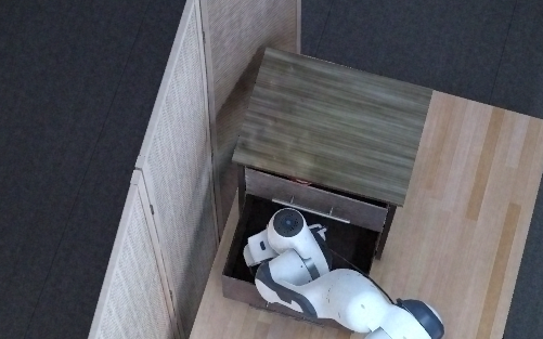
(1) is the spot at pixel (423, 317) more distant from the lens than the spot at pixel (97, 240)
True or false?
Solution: False
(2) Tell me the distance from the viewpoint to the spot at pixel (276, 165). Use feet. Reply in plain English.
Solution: Estimated at 10.3 feet.
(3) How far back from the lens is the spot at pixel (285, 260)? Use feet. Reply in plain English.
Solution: About 10.1 feet.
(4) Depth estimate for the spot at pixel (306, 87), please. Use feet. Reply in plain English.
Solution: Somewhere near 10.5 feet.
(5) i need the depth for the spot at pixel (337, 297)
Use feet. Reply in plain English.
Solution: Close to 9.3 feet.
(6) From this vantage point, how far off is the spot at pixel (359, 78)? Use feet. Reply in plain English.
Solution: The depth is 10.6 feet.
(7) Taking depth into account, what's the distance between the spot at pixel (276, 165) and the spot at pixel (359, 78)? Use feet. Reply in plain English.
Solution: 1.0 feet or so.
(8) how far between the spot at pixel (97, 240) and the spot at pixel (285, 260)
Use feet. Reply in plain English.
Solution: Around 4.7 feet, point to point.
